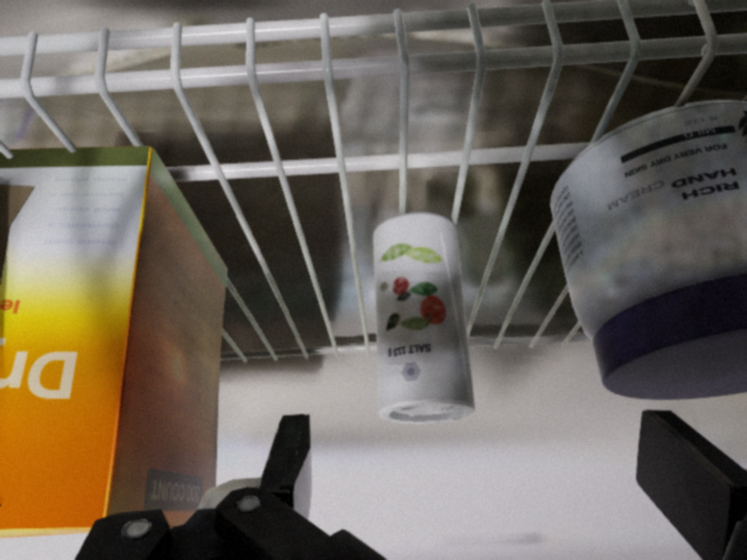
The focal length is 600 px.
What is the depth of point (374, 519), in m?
0.435
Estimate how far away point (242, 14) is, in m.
0.669
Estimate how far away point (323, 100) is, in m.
0.610
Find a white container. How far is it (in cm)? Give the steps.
Pixel: (414, 252)
Endpoints: (420, 212), (427, 423)
Apparent size = √((427 - 420)² + (423 - 212)²) = 211 px
True size ≈ 9.5 cm
Depth = focal length · true size / apparent size = 600 · 9.5 / 211 = 27.0 cm
